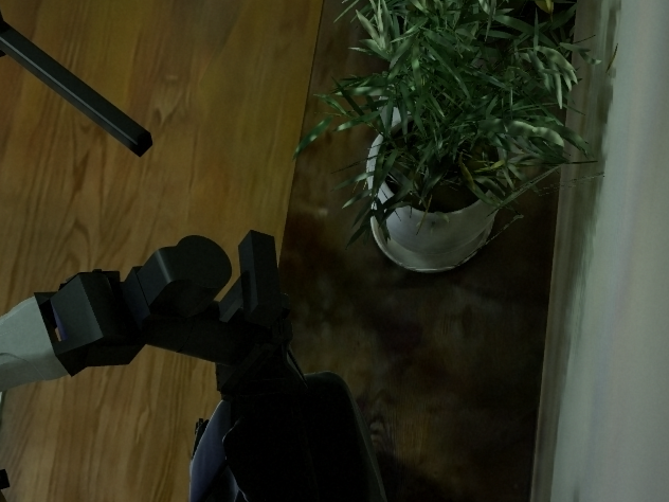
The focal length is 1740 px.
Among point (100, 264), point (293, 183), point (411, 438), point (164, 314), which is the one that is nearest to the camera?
point (164, 314)

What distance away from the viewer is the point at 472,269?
2.25 meters

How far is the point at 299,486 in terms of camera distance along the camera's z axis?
1668 millimetres

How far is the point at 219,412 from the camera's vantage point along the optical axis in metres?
1.73

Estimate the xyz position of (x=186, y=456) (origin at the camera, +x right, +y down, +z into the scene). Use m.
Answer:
(-0.251, 0.350, 2.949)

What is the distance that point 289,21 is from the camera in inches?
131.32

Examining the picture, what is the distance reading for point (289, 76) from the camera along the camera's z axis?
129.16 inches

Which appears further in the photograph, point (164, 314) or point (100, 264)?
point (100, 264)

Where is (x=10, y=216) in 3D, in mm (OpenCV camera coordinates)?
(-590, -63, 3155)

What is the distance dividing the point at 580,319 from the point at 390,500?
33.7cm

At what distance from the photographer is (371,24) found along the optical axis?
6.228 feet

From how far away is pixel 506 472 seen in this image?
212.4 cm

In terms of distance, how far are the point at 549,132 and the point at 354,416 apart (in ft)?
1.24

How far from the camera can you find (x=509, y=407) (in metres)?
2.16

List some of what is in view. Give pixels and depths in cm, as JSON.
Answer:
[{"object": "green potted plant", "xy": [417, 196], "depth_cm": 205.1}]

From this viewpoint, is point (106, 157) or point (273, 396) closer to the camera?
point (273, 396)

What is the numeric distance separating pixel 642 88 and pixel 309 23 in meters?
1.81

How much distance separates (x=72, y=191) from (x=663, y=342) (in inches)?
82.42
